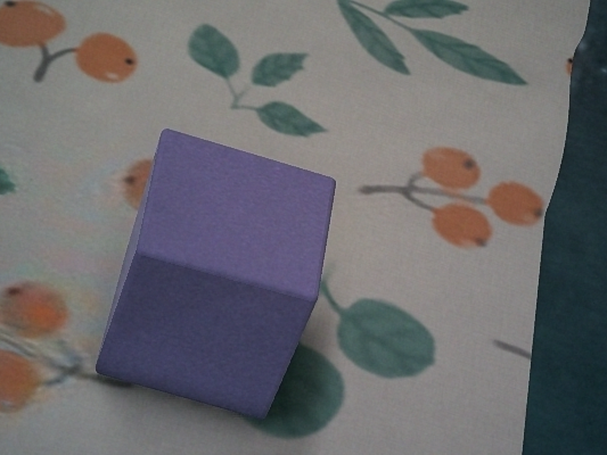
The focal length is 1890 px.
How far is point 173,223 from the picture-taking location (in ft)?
1.670

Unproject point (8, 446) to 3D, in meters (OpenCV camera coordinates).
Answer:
(-0.079, 0.059, 0.505)

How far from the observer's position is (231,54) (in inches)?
25.82

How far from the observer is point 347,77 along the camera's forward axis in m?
0.665

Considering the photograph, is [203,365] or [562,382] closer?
[203,365]

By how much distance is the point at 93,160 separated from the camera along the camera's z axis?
0.596 metres

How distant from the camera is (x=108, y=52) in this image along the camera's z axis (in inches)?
25.07

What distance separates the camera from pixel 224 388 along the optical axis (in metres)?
0.530

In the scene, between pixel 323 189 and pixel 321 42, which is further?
pixel 321 42

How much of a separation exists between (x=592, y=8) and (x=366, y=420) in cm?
26.1

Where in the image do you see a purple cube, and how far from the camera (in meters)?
[205, 334], 0.517 meters

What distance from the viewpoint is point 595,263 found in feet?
2.075

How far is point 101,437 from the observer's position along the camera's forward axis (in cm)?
51.6

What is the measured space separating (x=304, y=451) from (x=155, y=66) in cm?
16.6

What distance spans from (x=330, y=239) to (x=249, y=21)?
0.357ft

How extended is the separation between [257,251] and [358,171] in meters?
0.126

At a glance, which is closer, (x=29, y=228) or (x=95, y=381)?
(x=95, y=381)

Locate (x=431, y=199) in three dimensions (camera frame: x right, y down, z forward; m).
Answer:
(0.043, -0.009, 0.630)
